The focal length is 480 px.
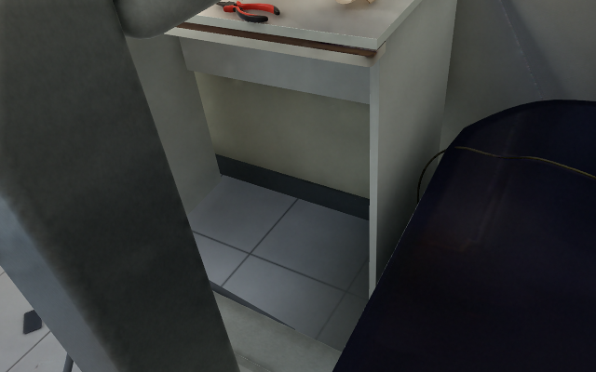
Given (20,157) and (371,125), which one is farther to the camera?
(371,125)

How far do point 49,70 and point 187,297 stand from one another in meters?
0.336

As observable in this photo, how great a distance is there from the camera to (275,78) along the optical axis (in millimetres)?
1445

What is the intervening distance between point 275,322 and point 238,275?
20.54 inches

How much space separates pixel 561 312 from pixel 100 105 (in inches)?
24.59

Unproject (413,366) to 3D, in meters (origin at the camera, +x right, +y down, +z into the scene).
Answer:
(0.146, 0.230, 0.605)

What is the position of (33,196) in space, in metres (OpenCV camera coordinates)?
(-0.214, 0.009, 0.386)

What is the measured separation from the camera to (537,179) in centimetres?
85.1

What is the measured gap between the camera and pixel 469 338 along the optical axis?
62.7cm

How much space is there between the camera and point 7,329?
148.7 cm

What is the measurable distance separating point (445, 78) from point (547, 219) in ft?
1.654

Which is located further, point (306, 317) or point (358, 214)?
point (358, 214)

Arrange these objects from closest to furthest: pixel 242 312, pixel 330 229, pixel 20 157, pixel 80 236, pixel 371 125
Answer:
1. pixel 20 157
2. pixel 80 236
3. pixel 371 125
4. pixel 242 312
5. pixel 330 229

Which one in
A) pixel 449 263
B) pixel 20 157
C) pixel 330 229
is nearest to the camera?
pixel 20 157

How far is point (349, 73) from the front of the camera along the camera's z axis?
1304 millimetres

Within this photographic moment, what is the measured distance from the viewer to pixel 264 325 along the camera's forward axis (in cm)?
104.7

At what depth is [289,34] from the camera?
737mm

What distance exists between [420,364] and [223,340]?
0.949 feet

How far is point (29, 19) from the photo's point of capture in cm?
34.5

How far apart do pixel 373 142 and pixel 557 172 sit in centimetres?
34.3

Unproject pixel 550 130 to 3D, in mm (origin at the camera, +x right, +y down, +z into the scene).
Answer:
(507, -111, 956)

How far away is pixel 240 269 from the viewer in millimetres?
1586

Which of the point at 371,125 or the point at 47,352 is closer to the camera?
the point at 371,125
